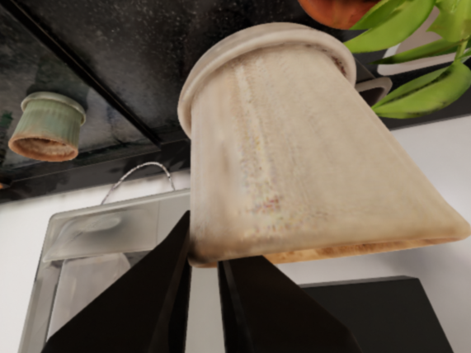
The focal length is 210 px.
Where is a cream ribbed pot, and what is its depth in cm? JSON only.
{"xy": [259, 182], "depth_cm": 6.2}
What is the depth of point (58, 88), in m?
0.38
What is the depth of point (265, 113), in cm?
7.4
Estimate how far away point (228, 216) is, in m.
0.06
